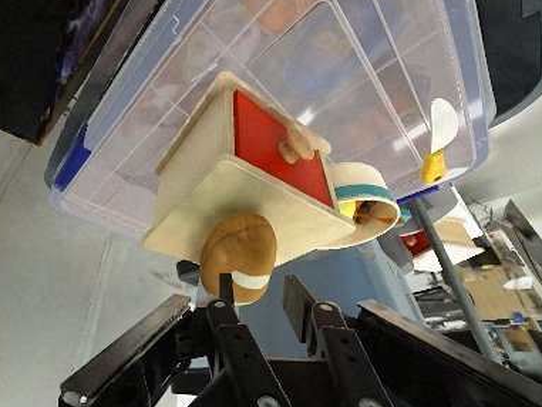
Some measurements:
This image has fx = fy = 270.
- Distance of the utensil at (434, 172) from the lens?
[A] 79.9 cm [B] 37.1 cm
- B
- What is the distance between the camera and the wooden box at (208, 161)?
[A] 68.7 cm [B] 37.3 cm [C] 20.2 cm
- C
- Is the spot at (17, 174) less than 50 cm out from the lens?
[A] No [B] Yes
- A
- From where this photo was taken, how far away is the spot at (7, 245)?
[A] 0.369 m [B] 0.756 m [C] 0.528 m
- B
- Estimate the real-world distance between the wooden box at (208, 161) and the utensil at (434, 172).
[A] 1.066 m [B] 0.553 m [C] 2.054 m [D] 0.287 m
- D
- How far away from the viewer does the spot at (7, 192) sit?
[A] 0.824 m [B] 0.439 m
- A
